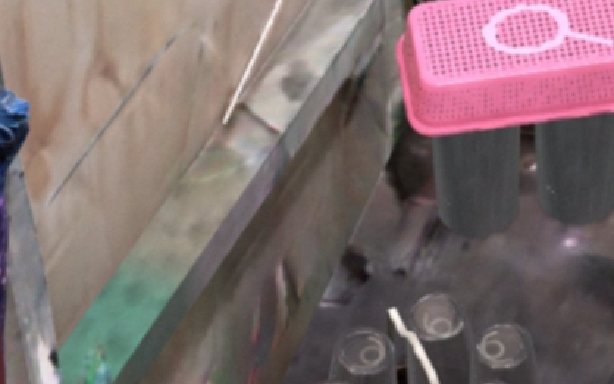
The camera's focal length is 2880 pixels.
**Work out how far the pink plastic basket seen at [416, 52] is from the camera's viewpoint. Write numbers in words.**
Two hundred sixty-six centimetres.

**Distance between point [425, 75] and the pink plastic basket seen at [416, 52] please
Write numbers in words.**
Three centimetres.

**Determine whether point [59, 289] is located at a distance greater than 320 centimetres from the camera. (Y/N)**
N.

